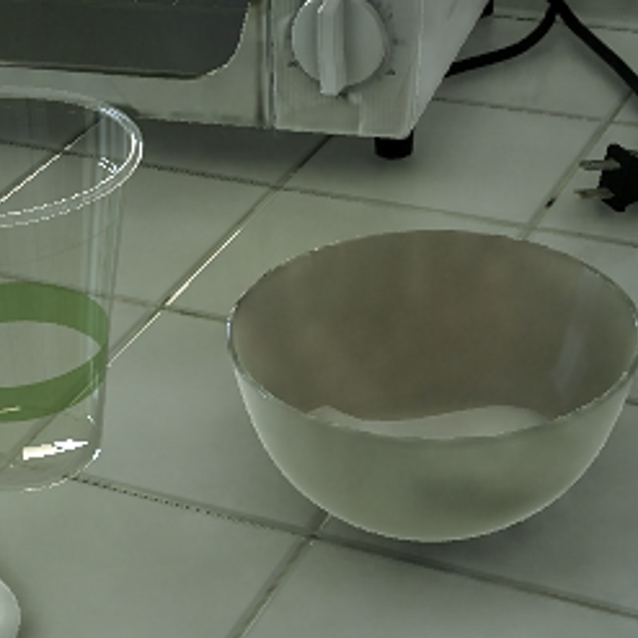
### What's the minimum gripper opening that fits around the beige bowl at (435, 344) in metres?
0.110

